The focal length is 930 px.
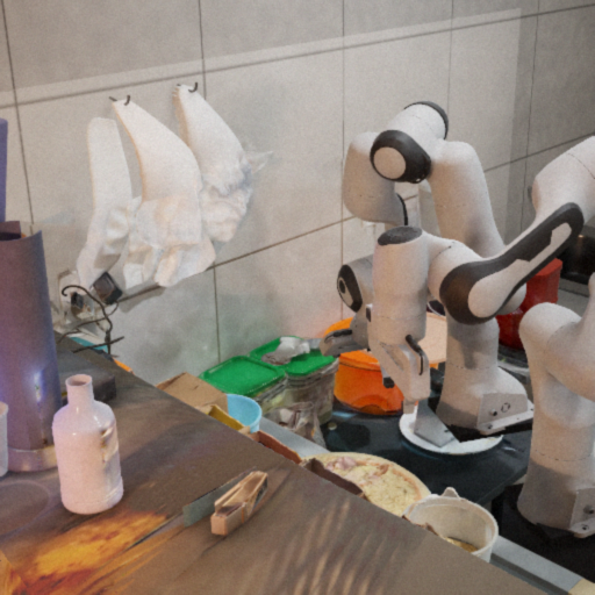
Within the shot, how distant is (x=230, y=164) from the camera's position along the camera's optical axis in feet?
6.667

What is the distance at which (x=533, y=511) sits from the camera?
5.661 ft

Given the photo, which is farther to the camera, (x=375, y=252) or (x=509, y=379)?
(x=509, y=379)

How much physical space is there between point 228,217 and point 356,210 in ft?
0.982

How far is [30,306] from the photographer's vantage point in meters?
1.222

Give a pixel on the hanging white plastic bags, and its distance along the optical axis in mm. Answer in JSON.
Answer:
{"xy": [176, 220], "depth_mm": 1908}

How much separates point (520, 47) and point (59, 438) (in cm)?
229.0

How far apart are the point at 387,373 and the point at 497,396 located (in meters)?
0.505

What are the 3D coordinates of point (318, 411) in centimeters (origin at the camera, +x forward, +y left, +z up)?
(239.8, -5.5, -29.4)

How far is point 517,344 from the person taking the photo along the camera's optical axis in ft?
8.336

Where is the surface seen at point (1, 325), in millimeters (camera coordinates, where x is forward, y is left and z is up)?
(1224, 387, -37)

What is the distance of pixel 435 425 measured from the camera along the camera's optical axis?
90.89 inches

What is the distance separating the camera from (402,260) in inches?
56.65

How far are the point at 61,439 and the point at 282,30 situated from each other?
1.368 m

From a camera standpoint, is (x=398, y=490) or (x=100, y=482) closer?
(x=100, y=482)

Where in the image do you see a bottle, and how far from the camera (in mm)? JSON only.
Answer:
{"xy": [91, 492], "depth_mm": 1183}

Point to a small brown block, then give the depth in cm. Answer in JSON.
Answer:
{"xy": [229, 509], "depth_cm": 115.6}

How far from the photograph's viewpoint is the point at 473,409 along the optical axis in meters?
2.016

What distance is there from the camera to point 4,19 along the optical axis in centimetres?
172.4

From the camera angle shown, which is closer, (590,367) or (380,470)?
(590,367)
